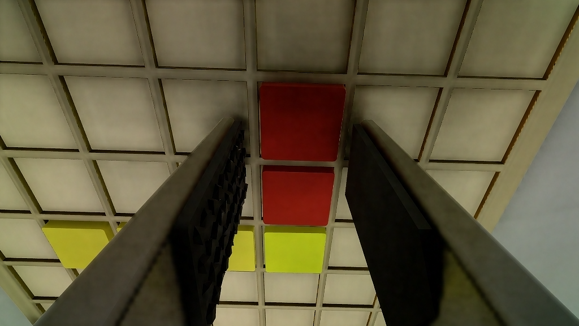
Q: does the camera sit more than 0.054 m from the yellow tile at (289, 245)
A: Yes
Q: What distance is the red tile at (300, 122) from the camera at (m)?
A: 0.090 m
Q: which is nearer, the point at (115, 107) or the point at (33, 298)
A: The point at (115, 107)
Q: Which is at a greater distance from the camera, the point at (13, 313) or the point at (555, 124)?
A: The point at (13, 313)
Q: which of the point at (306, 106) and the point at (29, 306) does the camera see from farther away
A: The point at (29, 306)
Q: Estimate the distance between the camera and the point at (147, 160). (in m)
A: 0.102 m
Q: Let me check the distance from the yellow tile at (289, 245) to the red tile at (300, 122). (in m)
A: 0.055 m
